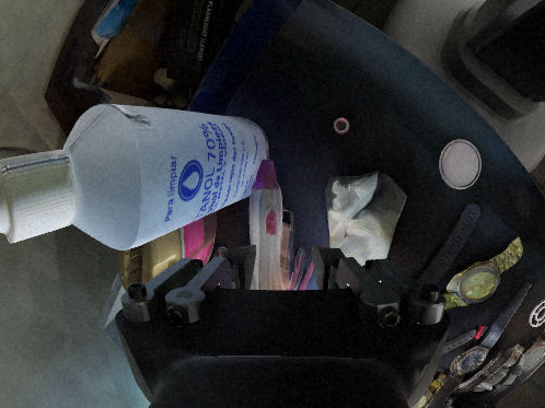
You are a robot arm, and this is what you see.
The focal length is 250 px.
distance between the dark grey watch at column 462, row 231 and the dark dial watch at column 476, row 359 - 174 mm
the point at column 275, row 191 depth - 206 mm
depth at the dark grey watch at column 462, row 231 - 183 mm
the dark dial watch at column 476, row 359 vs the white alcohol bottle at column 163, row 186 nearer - the white alcohol bottle
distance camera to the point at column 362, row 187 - 200 mm
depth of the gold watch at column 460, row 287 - 186 mm
